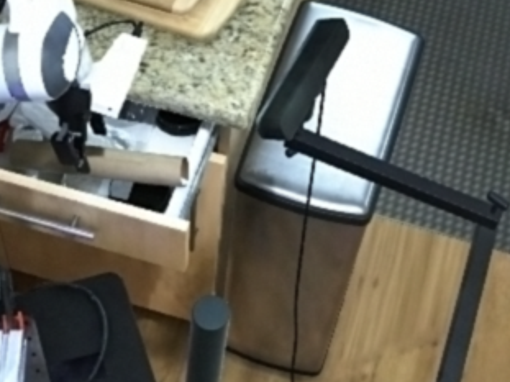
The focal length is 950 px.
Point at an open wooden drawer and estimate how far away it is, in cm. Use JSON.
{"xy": [125, 227], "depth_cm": 140.1}
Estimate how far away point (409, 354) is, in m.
2.176
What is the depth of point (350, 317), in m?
2.221
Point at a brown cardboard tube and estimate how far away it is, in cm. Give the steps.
Location: (28, 156)
Edges: (10, 152), (188, 172)
Apparent span = √((188 − 10)² + (172 − 152)²) = 179 px
Physical span ≈ 27.9 cm
Distance from the camera = focal length × physical span ÷ apparent span = 950 × 27.9 ÷ 179 = 148.1 cm
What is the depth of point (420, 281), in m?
2.289
